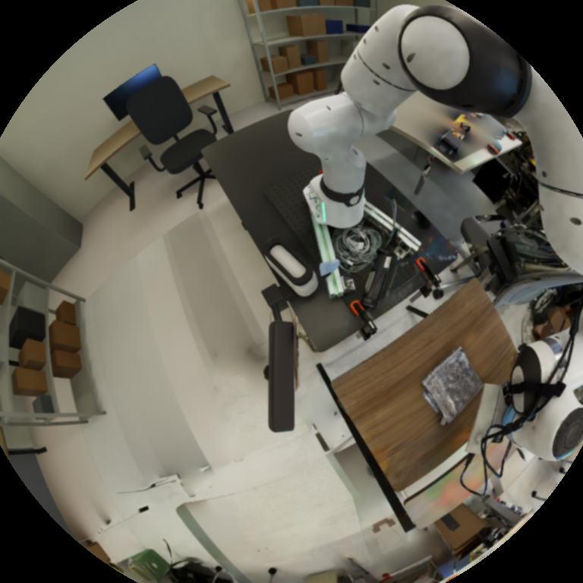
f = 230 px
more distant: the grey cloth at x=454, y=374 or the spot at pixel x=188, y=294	the spot at pixel x=188, y=294
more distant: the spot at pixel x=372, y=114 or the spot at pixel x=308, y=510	the spot at pixel x=308, y=510
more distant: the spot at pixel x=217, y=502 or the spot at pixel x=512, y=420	the spot at pixel x=217, y=502
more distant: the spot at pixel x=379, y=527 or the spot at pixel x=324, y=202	the spot at pixel x=379, y=527
